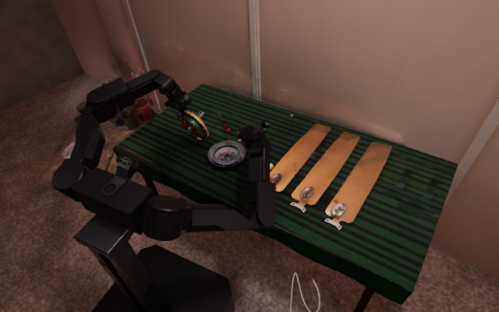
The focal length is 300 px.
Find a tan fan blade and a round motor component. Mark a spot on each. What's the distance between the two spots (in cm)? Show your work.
Tan fan blade: at (357, 186), depth ≈ 142.9 cm
Round motor component: at (201, 132), depth ≈ 153.3 cm
Offset in the image plane ≈ 79.7 cm
Depth offset = 153.3 - 142.9 = 10.4 cm
Distance = √(offset in the image plane² + depth offset²) = √(79.7² + 10.4²) = 80.4 cm
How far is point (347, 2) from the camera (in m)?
1.394
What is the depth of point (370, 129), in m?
1.710
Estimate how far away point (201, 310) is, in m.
1.505
